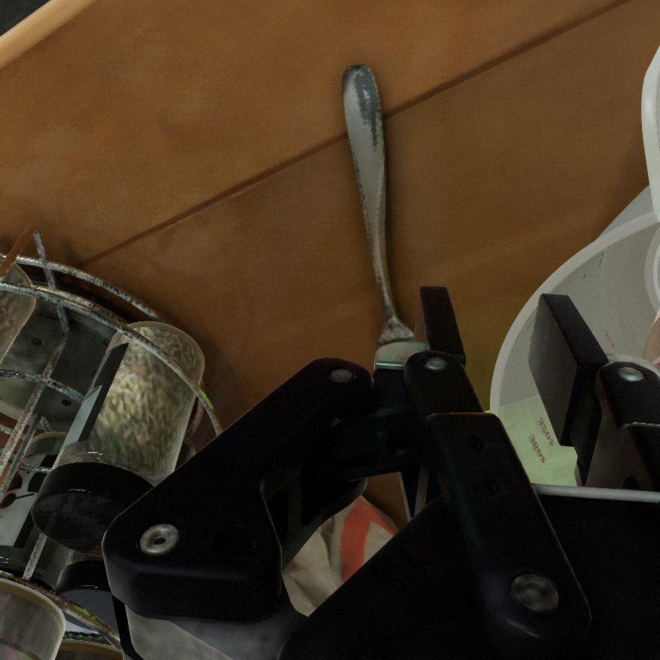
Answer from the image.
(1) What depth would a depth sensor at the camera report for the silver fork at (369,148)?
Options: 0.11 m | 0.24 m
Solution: 0.24 m
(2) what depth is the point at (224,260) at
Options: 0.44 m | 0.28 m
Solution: 0.28 m
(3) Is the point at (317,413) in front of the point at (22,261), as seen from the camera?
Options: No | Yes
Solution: Yes
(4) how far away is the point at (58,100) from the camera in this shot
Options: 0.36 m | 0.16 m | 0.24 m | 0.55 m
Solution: 0.24 m
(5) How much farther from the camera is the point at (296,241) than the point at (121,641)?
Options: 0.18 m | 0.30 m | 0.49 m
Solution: 0.18 m
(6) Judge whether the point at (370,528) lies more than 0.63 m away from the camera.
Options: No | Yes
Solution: No
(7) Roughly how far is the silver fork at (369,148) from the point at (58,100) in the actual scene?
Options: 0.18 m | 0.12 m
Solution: 0.12 m
